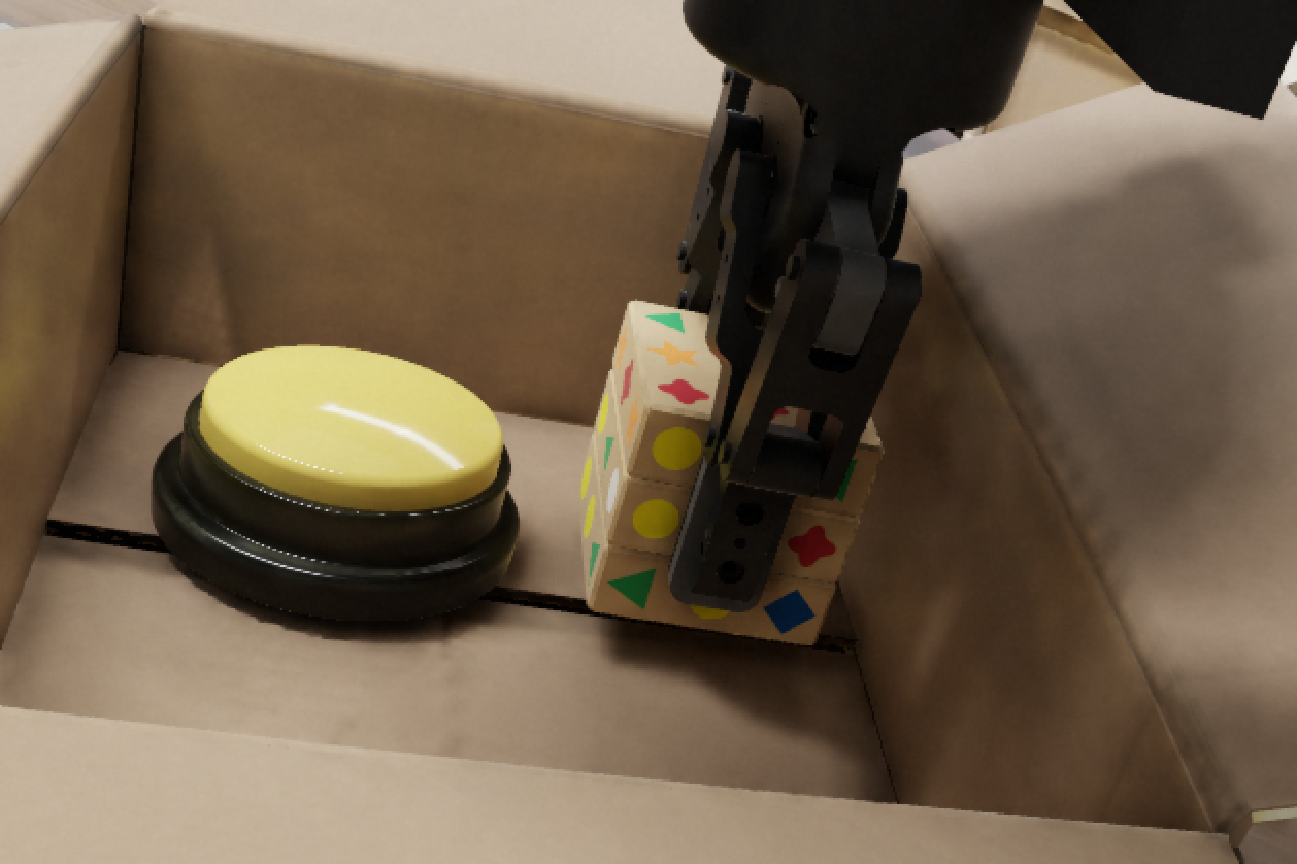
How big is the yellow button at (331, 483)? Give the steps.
Real size ≈ 8.3 cm
Endpoints: (151, 483), (509, 483)
Size in the image = 509 − 151 = 358 px
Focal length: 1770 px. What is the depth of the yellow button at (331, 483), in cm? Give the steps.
Distance = focal length × real size ÷ size in the image = 1770 × 8.3 ÷ 358 = 41.0 cm
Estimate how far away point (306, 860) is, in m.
0.21
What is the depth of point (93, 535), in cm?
41.2
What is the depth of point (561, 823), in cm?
23.1
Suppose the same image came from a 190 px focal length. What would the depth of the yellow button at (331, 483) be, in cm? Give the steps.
Distance = focal length × real size ÷ size in the image = 190 × 8.3 ÷ 358 = 4.4 cm
